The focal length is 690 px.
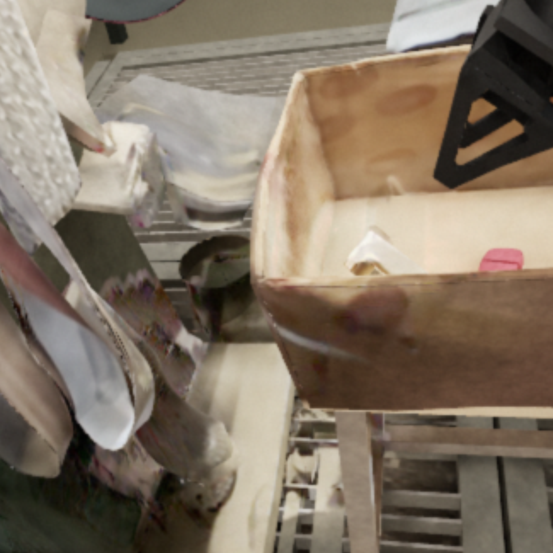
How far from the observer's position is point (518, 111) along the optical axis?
0.384 meters

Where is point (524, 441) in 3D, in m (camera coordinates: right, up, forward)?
(0.290, -0.197, 0.816)

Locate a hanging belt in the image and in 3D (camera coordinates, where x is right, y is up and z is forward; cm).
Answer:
(22, 388), at (-15.5, -6.9, 40.5)

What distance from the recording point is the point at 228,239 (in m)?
1.047

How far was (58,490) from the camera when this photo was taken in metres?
0.587

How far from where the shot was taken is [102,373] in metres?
0.442

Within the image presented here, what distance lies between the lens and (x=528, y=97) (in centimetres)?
37.0

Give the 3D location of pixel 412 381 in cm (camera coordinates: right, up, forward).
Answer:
(8.6, -6.9, 44.4)

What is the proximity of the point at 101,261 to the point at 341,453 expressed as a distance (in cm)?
31.2

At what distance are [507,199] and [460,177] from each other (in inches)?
8.21

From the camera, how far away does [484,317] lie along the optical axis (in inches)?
15.52

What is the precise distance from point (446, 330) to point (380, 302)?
1.75 inches

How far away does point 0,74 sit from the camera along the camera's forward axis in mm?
370

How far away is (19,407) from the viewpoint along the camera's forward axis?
1.316ft
